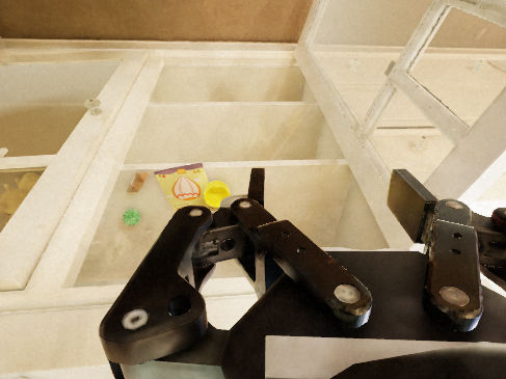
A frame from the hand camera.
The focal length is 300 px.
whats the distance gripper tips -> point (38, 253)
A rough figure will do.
0.44 m
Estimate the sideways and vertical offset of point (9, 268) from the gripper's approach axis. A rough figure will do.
left: 0.36 m, down: 0.19 m
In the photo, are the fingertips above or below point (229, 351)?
above
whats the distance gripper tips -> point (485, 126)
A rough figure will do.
0.28 m
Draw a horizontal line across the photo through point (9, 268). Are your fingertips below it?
no
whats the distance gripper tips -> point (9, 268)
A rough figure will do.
0.44 m
